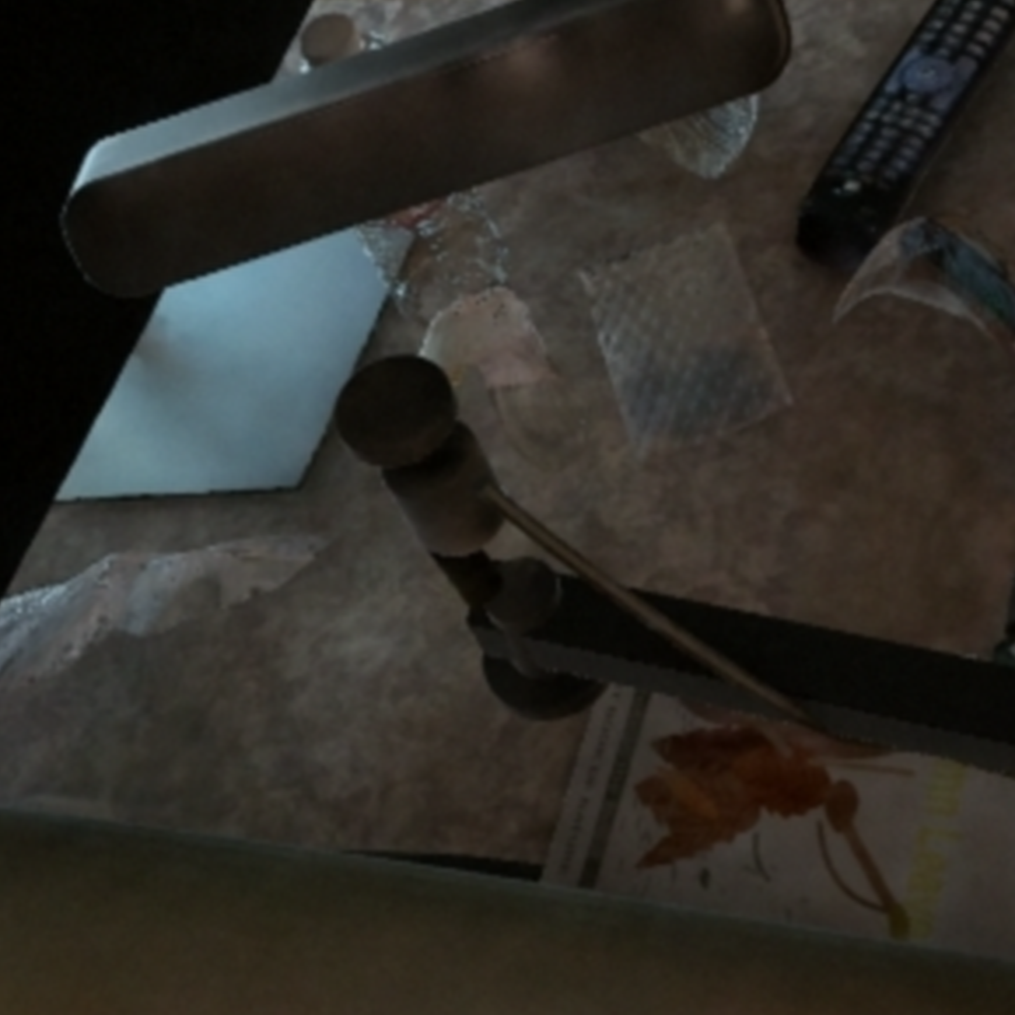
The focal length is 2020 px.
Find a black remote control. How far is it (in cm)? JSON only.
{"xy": [915, 127], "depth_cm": 104.2}
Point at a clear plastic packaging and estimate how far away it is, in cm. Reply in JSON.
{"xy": [540, 404], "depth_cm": 101.8}
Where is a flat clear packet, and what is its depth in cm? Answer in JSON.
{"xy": [719, 372], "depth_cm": 101.2}
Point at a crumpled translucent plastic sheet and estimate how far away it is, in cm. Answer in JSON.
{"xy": [201, 575], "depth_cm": 100.7}
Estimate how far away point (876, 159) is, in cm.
103.3
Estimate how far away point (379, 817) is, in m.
0.94
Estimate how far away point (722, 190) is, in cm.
108.6
